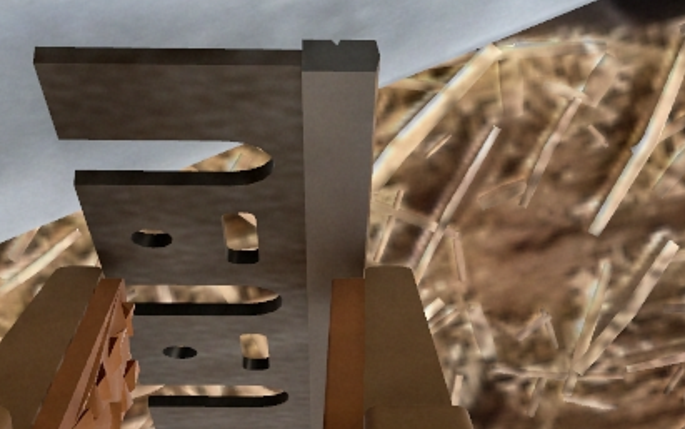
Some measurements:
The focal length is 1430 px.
Which one is more in the foreground, pixel (520, 159) or the grey slotted planer blade at pixel (330, 124)? The grey slotted planer blade at pixel (330, 124).
depth from camera for the loose wood shaving at pixel (600, 224)
(Unit: millimetres) 299 millimetres.
Say how far the grey slotted planer blade at pixel (330, 124) is from pixel (130, 237). (Unit: millimetres) 28 millimetres.
500 millimetres — is pixel (292, 45) closer than that to the camera? Yes.
